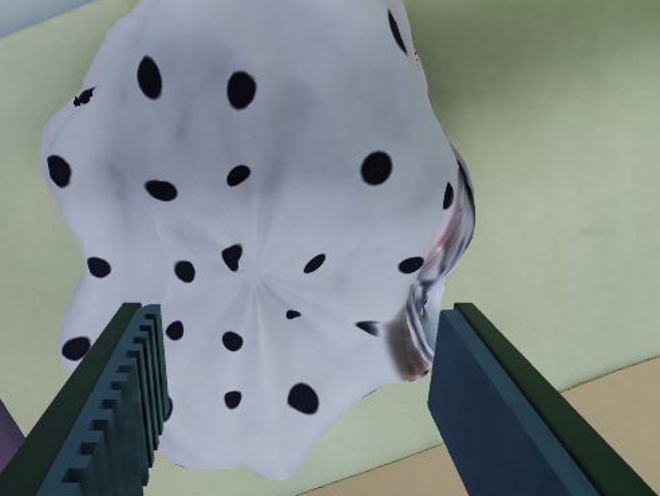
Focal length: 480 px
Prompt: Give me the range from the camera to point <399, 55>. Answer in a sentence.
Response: From the viewpoint of this photo, point <399, 55> is 6.7 inches away.

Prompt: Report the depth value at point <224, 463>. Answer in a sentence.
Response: Point <224, 463> is at a depth of 8.5 inches.

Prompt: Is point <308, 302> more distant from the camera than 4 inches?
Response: yep

